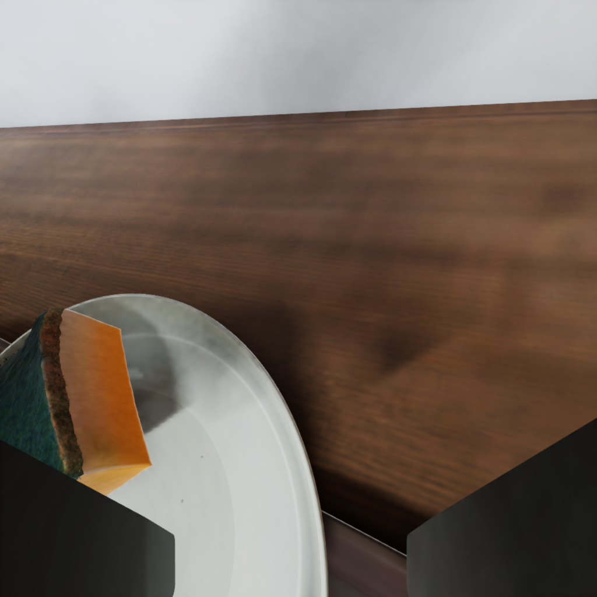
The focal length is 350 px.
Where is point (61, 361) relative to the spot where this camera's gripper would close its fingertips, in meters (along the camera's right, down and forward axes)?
(-0.067, -0.035, 0.031)

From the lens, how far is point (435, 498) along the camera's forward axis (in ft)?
0.411

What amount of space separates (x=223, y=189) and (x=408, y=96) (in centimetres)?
12.9

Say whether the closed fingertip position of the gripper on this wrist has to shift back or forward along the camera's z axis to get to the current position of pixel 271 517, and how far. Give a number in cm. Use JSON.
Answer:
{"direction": "forward", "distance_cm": 4.7}

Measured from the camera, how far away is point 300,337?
16.9 centimetres

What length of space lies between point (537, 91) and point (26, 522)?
0.845 ft

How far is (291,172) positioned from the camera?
0.738 feet

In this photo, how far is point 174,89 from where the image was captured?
0.268 metres

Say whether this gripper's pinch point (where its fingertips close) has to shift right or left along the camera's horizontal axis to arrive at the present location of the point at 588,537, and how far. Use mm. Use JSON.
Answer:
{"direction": "right", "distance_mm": 25}

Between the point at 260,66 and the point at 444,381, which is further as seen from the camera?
the point at 260,66

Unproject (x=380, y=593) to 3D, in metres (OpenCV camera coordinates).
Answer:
(0.026, 0.095, 0.114)

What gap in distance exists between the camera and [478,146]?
19.3 cm

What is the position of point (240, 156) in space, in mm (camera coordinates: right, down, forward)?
(-41, -99, 247)

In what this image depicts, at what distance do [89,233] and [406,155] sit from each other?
22.2 cm

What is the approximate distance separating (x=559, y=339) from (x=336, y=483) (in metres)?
0.103

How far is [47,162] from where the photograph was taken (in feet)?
1.060

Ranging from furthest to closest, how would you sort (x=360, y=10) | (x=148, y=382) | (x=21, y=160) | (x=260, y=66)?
1. (x=21, y=160)
2. (x=260, y=66)
3. (x=360, y=10)
4. (x=148, y=382)

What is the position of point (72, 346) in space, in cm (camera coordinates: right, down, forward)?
(-7.0, 1.5, 10.9)

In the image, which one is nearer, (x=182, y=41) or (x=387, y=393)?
(x=387, y=393)

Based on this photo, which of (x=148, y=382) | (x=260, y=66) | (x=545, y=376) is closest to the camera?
(x=545, y=376)

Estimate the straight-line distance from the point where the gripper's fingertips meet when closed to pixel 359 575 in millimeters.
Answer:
61

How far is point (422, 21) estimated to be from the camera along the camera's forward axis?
0.179 meters

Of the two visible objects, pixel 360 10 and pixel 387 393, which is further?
pixel 360 10

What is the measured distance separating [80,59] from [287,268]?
24.6 cm

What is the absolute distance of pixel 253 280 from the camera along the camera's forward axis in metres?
0.193

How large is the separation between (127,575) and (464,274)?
157 millimetres

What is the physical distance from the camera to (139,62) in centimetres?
25.6
